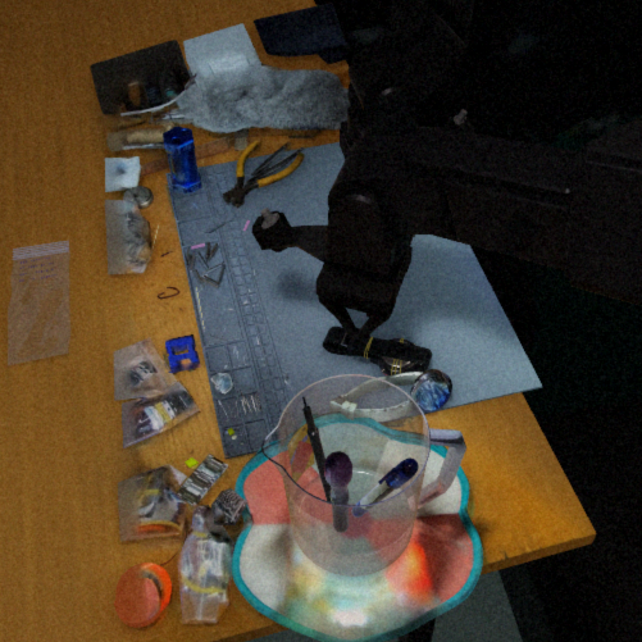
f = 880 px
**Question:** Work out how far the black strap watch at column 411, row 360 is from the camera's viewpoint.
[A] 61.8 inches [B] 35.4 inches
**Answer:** B

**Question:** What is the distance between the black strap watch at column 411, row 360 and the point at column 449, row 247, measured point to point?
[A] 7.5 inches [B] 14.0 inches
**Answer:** A

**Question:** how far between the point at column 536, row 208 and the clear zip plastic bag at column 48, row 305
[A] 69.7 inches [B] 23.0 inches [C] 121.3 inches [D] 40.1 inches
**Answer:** B

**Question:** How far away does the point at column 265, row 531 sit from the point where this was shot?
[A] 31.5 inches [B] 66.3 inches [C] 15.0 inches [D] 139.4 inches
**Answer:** A

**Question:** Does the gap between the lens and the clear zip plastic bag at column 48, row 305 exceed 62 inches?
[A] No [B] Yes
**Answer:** A

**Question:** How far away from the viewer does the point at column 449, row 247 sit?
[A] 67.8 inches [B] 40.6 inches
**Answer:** B

